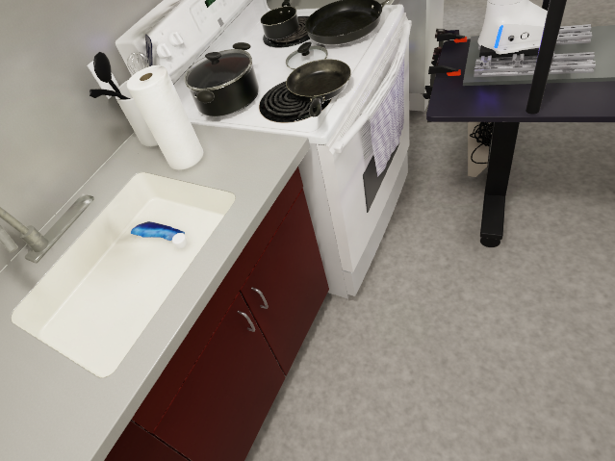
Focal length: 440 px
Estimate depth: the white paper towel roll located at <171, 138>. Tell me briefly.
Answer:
Maybe 3.8ft.
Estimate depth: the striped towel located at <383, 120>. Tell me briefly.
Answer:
Maybe 4.7ft.
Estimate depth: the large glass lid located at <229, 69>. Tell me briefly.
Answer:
Maybe 4.3ft.
